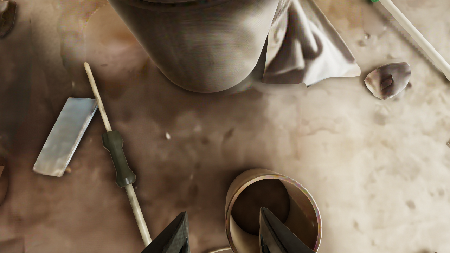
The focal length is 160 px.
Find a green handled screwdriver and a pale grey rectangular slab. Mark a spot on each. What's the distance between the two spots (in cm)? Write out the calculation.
Green handled screwdriver: pixel (427, 45), depth: about 16.0 cm
Pale grey rectangular slab: pixel (56, 164), depth: about 14.8 cm
Gap across the image: about 37.1 cm
Depth gap = 16.0 - 14.8 = 1.2 cm
Straight-line distance = sqrt(gap across the image^2 + depth gap^2) = sqrt(37.1^2 + 1.2^2) = 37.1 cm
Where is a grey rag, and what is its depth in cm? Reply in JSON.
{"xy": [312, 38], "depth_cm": 14.0}
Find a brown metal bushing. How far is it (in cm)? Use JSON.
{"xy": [310, 218], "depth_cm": 10.8}
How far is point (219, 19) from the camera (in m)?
0.072
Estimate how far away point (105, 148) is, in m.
0.142
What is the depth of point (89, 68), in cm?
16.0
